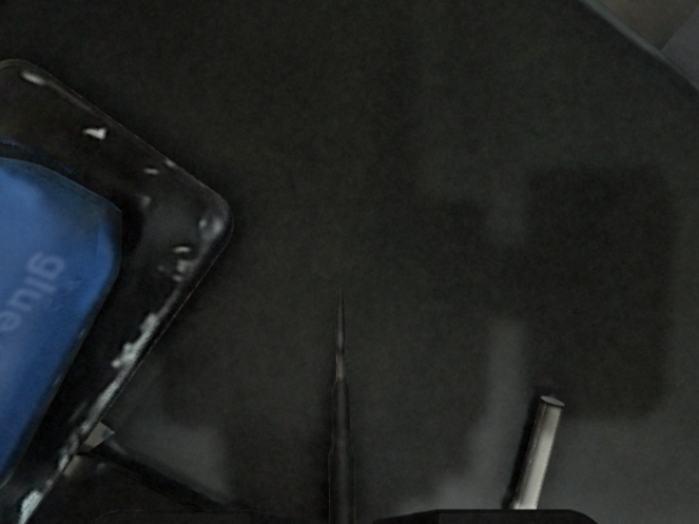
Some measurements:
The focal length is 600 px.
Measured from the camera, the point at 687,289 is 0.17 m away.
The picture puts the point at 285,3 at a depth of 0.16 m.
Along the camera's viewing axis, the point at 171,353 is 0.17 m out.
Seen from the camera, the point at 694,34 lies at a depth of 0.17 m.
Relative to the camera, the point at 545,54 sits at a depth of 0.16 m.
From the lens, the point at 658,499 is about 0.18 m away.
The depth of the point at 564,152 is 0.17 m.
